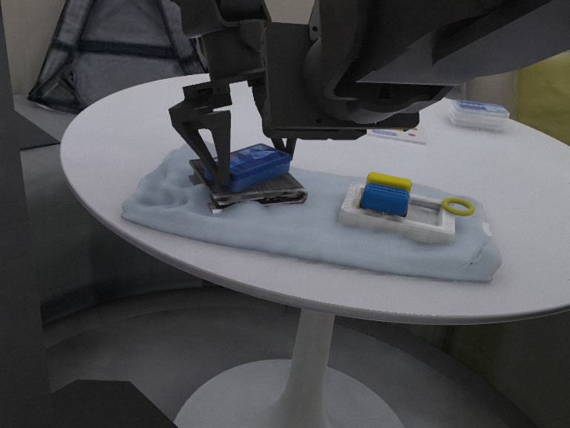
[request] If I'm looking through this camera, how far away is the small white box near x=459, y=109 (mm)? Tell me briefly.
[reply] Depth: 934 millimeters.
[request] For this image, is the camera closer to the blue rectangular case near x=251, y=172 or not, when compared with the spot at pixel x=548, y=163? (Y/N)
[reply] Y
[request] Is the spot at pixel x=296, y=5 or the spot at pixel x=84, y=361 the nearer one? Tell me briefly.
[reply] the spot at pixel x=84, y=361
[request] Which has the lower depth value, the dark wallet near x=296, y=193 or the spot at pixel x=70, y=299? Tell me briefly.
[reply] Should be the dark wallet near x=296, y=193.
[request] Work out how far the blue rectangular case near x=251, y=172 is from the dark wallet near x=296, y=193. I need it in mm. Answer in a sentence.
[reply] It's about 60 millimeters.
